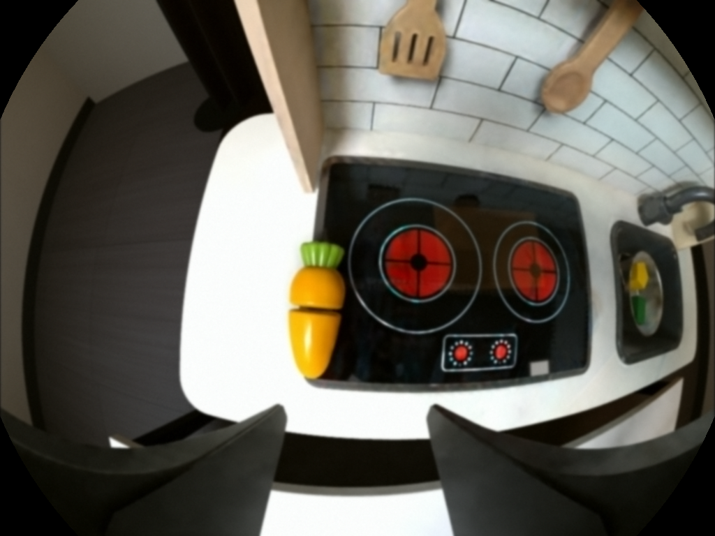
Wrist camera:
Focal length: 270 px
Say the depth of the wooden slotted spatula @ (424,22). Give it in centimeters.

9.9 centimeters.

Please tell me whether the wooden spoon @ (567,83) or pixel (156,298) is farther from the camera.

Pixel (156,298).

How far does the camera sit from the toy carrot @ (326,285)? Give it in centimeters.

16.2 centimeters.

